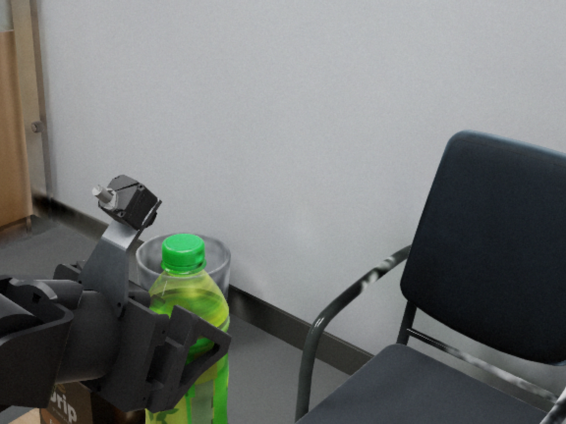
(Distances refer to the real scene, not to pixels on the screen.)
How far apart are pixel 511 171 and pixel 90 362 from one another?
1.165m

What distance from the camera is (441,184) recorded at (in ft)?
5.014

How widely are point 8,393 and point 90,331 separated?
0.064m

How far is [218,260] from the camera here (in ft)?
7.375

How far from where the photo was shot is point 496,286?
1.467 metres

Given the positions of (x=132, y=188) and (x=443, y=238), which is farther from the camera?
(x=443, y=238)

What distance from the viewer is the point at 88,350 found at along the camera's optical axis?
0.450 m

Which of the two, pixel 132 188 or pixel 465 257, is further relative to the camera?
pixel 465 257

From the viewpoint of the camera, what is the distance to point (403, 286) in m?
1.569

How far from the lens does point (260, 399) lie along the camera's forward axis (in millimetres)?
2024

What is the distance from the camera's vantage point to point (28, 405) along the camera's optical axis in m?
0.415

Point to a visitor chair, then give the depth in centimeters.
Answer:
[528, 260], 143.2 centimeters

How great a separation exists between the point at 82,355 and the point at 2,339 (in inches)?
2.50

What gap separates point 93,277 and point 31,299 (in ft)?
0.159

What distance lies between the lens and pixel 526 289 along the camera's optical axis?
143.2 cm

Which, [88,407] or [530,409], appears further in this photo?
[530,409]

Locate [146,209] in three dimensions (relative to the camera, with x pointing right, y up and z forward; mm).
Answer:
(-87, 2, 474)

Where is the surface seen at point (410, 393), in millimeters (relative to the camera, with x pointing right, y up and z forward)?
(262, -374, 1516)
